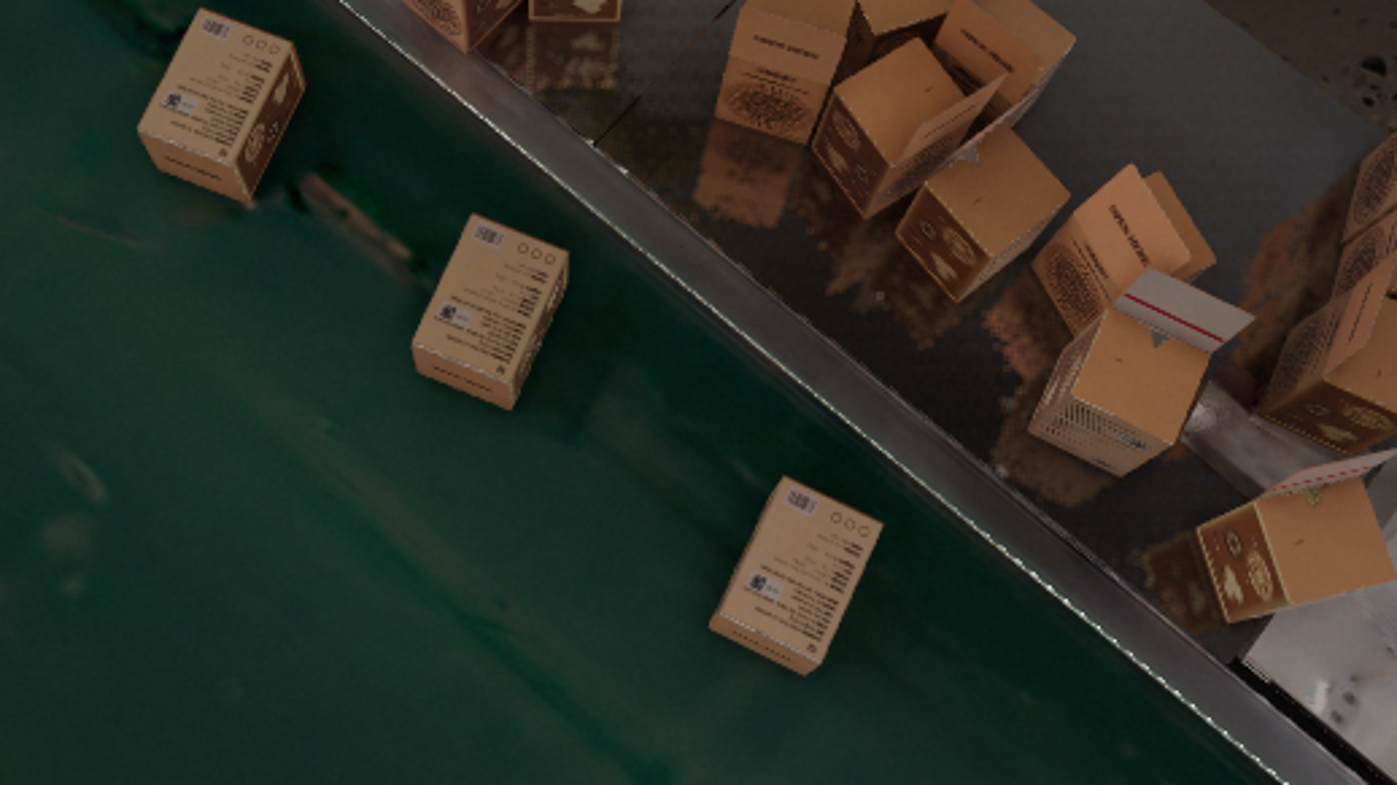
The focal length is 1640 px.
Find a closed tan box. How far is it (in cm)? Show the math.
Pixel: (780, 602)
Edges: (760, 653), (833, 499)
Size in the image = √((833 − 760)² + (653 − 499)²) = 170 px
Real size ≈ 11.6 cm
Depth = focal length × real size / size in the image = 1640 × 11.6 / 170 = 111.9 cm
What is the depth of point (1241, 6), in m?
2.116
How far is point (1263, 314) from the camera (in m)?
1.206
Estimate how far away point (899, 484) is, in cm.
116.2
